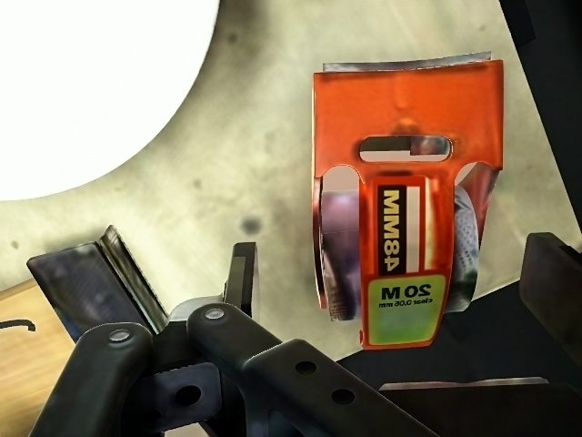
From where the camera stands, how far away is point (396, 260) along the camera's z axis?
6.57 inches

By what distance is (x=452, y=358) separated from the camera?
140.3 cm

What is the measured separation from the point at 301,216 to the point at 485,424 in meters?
0.149

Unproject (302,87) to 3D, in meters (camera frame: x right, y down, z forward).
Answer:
(0.004, -0.050, 0.209)

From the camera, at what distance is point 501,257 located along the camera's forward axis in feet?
0.780

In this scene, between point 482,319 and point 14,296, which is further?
point 482,319

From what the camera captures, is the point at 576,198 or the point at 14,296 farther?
the point at 576,198

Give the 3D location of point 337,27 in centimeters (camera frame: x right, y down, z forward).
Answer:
(1.7, -7.0, 20.1)

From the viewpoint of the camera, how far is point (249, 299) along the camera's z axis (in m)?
0.123

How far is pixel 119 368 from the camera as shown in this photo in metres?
0.097

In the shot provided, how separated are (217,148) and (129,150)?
57 mm

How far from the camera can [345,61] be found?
20.6cm

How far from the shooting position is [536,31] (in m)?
1.090

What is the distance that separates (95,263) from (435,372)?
134.3cm

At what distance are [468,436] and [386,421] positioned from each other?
1.5 centimetres

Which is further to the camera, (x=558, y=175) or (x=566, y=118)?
(x=566, y=118)

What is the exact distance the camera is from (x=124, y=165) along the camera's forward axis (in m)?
0.218
